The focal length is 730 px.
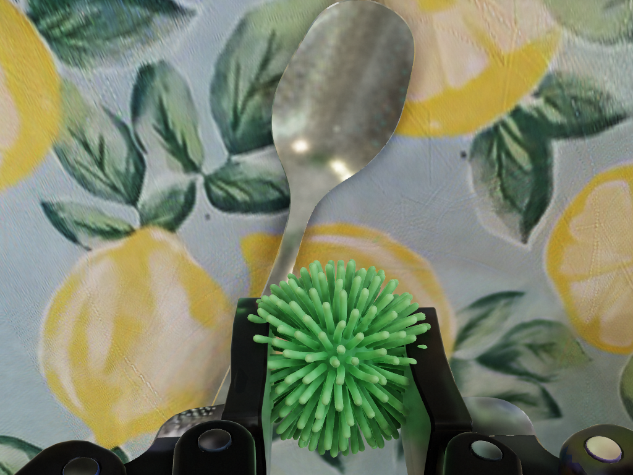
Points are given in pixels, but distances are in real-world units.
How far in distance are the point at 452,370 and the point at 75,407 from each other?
14.1cm

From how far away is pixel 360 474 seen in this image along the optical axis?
11.47 inches

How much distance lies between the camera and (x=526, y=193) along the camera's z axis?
0.24m

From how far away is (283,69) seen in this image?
0.724 ft

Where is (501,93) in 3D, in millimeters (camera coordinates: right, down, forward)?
(57, -44, 225)

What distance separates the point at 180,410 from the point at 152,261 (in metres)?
0.06

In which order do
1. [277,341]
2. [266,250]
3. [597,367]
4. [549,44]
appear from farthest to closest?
[597,367] → [266,250] → [549,44] → [277,341]

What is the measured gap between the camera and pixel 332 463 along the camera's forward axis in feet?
0.95

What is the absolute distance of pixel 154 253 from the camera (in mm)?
247

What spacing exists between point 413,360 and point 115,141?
13.7 centimetres

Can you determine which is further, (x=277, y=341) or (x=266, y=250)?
(x=266, y=250)

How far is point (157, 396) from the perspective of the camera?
27.3 centimetres

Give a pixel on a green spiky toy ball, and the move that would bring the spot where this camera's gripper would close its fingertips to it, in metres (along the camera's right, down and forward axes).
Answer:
(353,332), offset (0.003, -0.005, -0.018)

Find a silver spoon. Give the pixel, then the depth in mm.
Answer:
(322,128), 226 mm

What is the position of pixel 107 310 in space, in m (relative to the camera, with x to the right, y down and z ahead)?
(-0.073, 0.026, 0.257)

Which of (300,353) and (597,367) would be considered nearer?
(300,353)

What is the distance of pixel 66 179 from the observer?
23.6 cm

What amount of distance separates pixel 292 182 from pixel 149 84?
0.05 m

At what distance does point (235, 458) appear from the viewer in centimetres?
10.7
